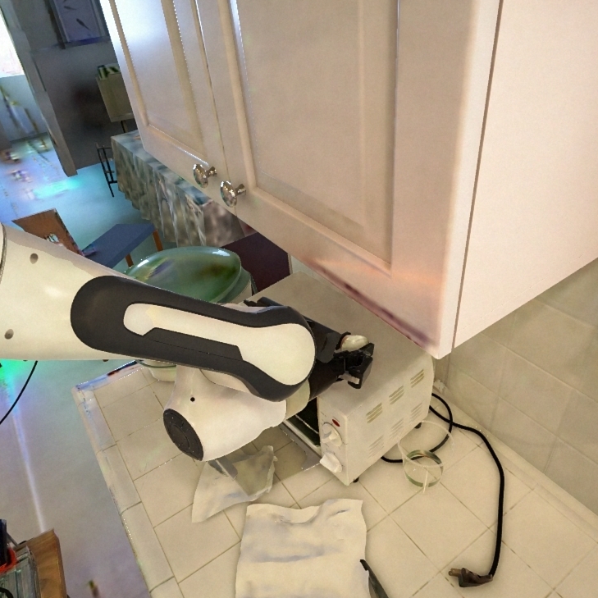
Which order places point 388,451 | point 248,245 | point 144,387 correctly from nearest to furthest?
point 388,451 < point 144,387 < point 248,245

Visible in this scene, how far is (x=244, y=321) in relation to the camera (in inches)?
17.65

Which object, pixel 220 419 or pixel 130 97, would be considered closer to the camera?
pixel 220 419

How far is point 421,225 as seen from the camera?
0.357 m

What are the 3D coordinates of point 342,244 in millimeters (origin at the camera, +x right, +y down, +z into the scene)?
(42, -54, 465)

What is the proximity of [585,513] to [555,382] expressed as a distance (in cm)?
23.7

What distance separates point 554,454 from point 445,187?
0.639 m

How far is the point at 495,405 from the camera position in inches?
33.23

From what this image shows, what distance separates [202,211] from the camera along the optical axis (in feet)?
8.076

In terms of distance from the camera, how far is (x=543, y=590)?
2.238ft

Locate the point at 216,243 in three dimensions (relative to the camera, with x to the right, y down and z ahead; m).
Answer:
(-0.440, -0.299, 2.542)

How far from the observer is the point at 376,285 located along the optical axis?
0.439 metres

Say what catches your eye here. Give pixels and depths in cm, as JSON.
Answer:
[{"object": "power plug", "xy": [466, 577], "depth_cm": 68.1}, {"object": "clear plastic cup", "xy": [438, 444], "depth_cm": 80.6}, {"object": "white tissue", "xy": [311, 572], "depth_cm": 72.1}]

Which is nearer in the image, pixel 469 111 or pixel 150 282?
pixel 469 111

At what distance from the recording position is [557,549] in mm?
725

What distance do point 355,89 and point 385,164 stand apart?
0.059 metres

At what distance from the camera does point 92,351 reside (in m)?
0.381

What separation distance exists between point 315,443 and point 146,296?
1.869 feet
